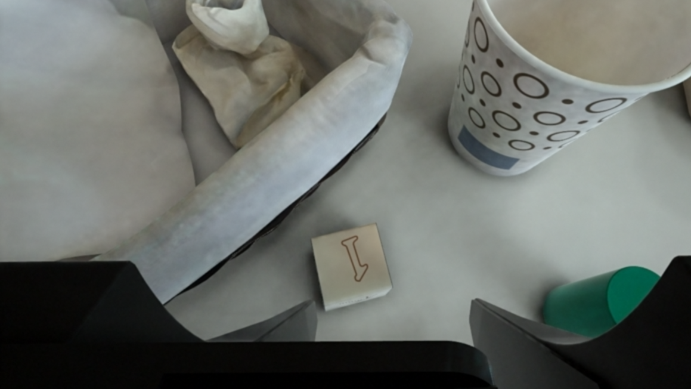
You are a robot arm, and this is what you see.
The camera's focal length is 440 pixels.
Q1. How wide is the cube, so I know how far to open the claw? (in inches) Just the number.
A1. 1.2

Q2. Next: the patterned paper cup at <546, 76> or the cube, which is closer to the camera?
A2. patterned paper cup

